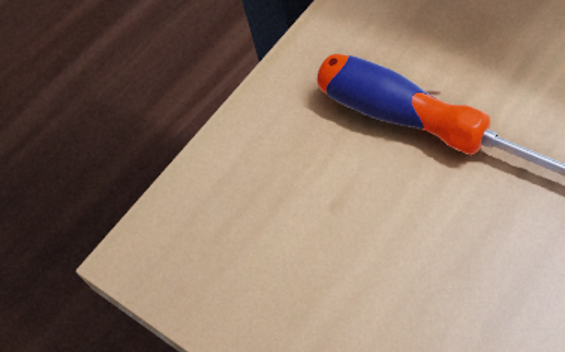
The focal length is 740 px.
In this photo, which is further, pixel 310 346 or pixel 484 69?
pixel 484 69

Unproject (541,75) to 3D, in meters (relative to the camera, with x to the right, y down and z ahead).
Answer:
(0.159, -0.062, 0.450)

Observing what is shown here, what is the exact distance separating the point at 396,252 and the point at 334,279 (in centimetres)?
3.7

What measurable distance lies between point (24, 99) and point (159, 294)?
4.027 ft

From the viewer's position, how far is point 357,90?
433mm

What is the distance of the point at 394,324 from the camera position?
0.383 m

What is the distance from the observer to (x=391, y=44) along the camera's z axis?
0.481 m

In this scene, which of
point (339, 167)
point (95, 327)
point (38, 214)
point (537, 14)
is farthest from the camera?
point (38, 214)

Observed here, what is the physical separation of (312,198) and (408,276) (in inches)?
2.86

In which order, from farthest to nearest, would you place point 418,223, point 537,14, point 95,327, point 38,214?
point 38,214
point 95,327
point 537,14
point 418,223

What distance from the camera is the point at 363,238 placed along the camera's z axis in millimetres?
411

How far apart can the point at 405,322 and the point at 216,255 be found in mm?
112

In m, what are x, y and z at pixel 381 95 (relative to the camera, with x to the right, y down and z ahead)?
(0.057, -0.047, 0.427)

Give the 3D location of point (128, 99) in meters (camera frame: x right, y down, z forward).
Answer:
(-0.309, -0.153, 1.485)

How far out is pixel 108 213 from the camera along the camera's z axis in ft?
4.431

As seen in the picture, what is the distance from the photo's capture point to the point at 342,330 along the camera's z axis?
0.386 metres

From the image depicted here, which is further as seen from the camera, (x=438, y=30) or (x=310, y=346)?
(x=438, y=30)

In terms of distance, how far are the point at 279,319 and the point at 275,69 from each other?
17.2 centimetres

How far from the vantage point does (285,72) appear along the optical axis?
19.00 inches

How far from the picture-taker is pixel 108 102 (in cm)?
148.9

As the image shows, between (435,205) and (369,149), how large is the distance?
54 mm

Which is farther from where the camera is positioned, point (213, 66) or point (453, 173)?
point (213, 66)

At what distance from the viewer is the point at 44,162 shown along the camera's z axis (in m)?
1.435
